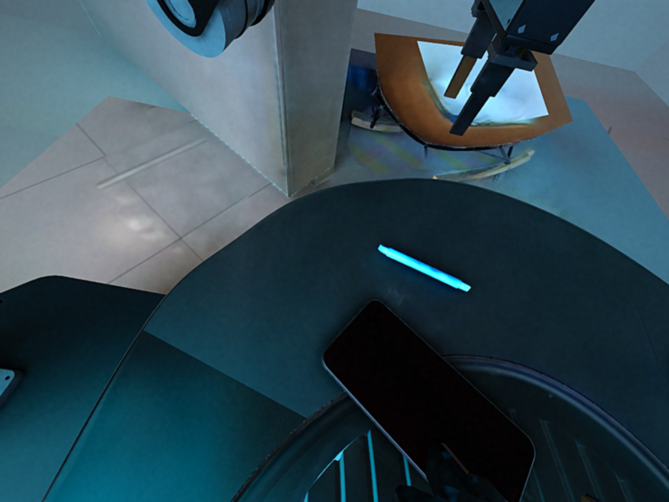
Q1. Is it the case that the surface at (541, 66) lies farther from the camera than the surface at (587, 297)? Answer yes or no.
A1. yes

Q2. Of the surface at (255, 410) and the surface at (668, 316), which one is farther from the camera?
A2. surface at (668, 316)

Q3. depth of the surface at (498, 314)
Report lengths in mm. Number only.
A3. 201

Q4. Depth of the surface at (262, 359) from the viewer (mm)? Number only.
A4. 163

Q5. depth of the surface at (428, 425)
Report lengths in mm. Number only.
A5. 149

